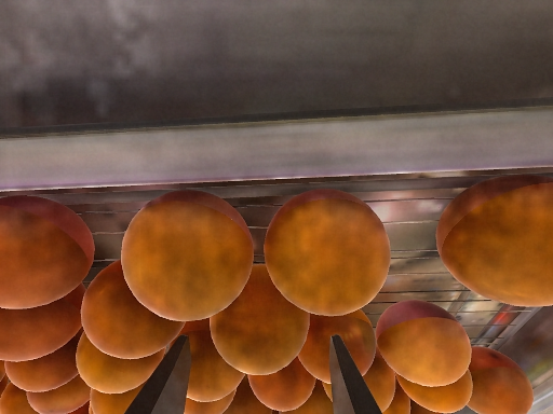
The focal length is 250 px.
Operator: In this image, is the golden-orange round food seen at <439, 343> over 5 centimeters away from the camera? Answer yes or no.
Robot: yes
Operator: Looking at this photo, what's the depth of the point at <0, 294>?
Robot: about 7.0 centimeters
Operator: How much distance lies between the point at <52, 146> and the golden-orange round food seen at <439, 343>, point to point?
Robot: about 14.0 centimeters
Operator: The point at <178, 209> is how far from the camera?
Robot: about 6.6 centimeters
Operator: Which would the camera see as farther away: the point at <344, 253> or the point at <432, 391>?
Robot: the point at <432, 391>
